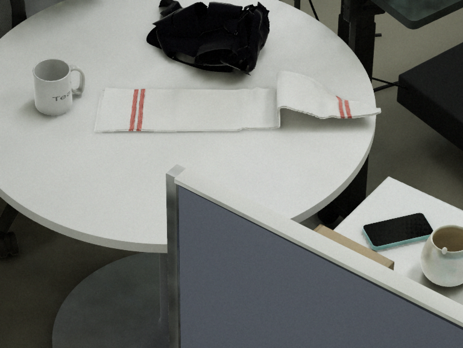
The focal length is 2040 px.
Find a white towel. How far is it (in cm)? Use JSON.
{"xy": [138, 107], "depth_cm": 449.1}
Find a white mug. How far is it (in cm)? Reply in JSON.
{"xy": [49, 88], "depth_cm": 441.5}
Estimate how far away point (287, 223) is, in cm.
342.4
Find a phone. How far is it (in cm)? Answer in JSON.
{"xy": [409, 225], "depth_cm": 422.8}
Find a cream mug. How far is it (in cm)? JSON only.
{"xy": [450, 265], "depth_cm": 405.2}
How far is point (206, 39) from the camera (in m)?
4.613
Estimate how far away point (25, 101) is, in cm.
450.1
